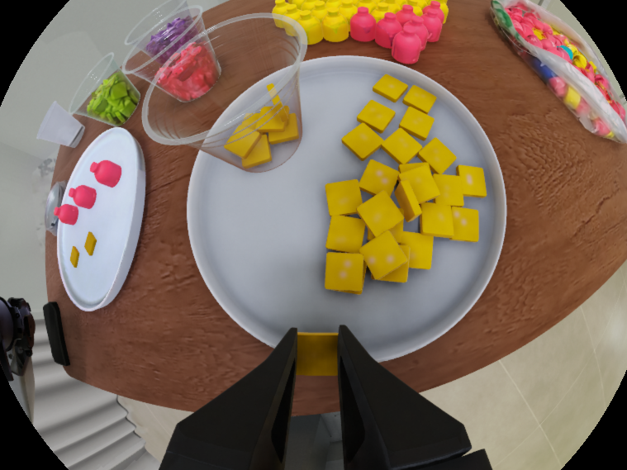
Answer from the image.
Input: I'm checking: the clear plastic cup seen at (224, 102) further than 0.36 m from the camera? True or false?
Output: false
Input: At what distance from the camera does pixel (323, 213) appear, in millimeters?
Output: 157 mm
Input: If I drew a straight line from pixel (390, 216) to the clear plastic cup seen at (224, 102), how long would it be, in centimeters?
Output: 14.9 cm
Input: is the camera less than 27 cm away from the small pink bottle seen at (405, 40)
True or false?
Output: true
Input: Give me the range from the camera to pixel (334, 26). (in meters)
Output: 0.168 m
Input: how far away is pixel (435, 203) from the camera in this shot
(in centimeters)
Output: 14.1 cm
